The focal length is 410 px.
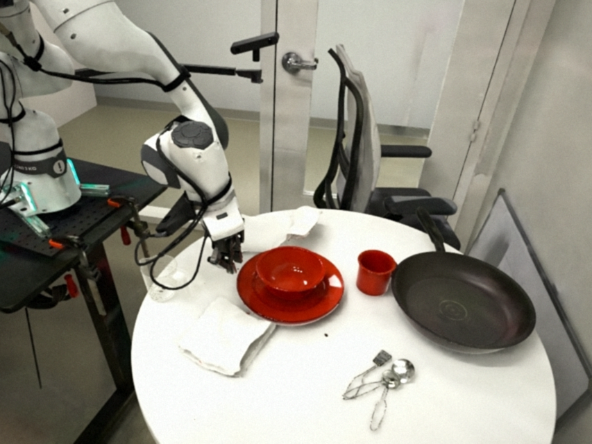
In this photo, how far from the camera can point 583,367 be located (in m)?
1.101

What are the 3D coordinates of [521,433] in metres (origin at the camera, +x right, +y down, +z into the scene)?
(0.407, 0.383, 0.767)

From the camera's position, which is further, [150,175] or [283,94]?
[283,94]

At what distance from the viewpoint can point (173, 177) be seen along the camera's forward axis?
0.721 metres

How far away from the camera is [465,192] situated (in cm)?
206.4

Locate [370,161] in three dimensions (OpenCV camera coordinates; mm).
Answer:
(253, -208, 1433)

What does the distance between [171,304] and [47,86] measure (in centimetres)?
58.0

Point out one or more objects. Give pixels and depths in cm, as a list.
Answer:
- office chair (364, 134): 140.1 cm
- red mug (379, 265): 106.9 cm
- towel (225, 325): 89.4 cm
- small steel ladle (391, 381): 82.9 cm
- red bowl (300, 272): 105.4 cm
- black frying pan (443, 290): 106.0 cm

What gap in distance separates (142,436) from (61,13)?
4.472 ft

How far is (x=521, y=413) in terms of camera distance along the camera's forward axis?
0.799m

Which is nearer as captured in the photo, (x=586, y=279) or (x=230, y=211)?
(x=230, y=211)

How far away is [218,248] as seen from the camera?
2.694 feet

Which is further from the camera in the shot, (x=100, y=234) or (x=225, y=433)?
(x=100, y=234)

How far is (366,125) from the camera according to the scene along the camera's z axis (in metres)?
1.376

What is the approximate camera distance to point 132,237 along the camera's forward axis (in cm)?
236.9

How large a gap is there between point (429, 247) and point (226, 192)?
71.0 centimetres

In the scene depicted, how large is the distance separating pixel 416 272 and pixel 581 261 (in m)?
0.506

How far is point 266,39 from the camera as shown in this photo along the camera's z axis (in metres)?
1.366
